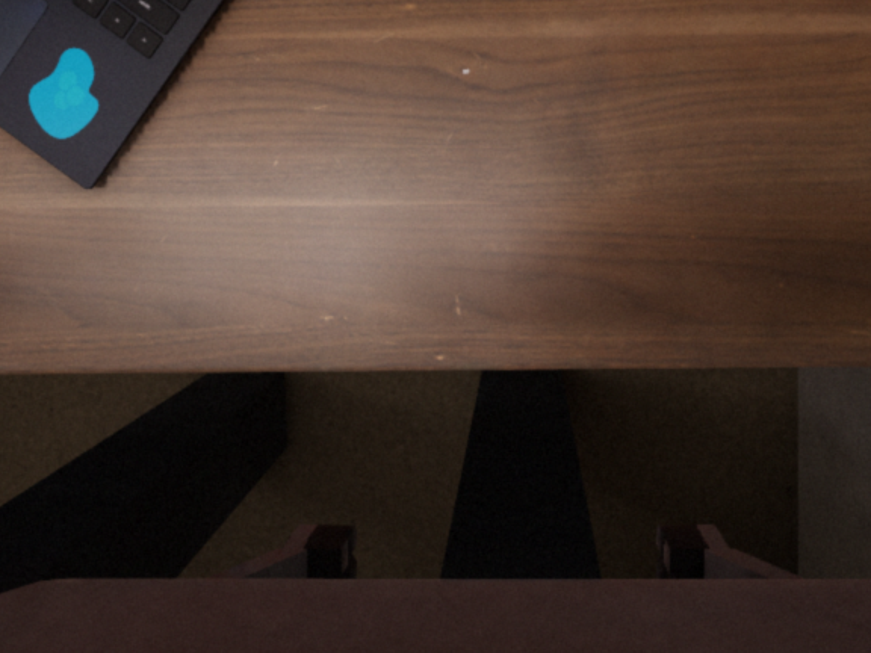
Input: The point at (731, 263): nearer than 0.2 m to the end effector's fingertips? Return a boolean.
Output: False
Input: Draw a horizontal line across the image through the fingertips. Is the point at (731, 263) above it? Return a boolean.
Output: True
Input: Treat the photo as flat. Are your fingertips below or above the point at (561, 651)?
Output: Above
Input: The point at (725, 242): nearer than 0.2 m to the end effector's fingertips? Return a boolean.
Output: False
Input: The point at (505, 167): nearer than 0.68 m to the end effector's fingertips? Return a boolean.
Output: True
